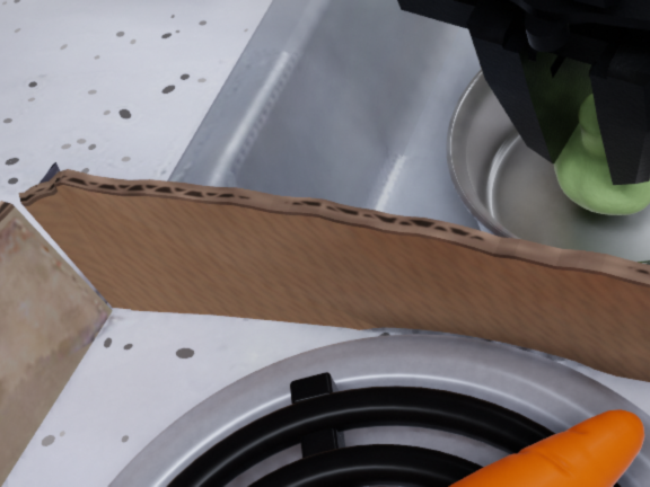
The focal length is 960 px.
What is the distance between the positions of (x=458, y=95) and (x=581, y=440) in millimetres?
196

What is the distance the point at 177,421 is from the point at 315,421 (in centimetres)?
3.4

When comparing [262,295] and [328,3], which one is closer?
[262,295]

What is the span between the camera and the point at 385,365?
0.597 ft

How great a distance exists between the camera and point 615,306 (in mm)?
153

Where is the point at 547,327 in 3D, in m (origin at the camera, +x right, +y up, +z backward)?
(0.040, -0.015, -0.170)

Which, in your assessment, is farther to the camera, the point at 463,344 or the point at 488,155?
the point at 488,155

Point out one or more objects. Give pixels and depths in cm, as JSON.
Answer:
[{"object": "cardboard fence", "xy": [640, 341], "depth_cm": 16.1}]

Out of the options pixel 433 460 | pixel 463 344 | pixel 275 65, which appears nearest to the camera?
pixel 433 460

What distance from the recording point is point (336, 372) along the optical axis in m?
0.184

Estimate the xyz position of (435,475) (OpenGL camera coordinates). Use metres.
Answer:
(0.018, -0.038, -0.158)

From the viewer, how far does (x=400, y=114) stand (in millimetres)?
308

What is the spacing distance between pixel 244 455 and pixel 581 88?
0.453 ft

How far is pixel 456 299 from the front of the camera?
0.569ft

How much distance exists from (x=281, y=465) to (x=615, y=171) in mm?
114

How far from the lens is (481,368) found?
0.579 feet

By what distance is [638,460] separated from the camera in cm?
15.9

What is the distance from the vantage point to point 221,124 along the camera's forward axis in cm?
24.3
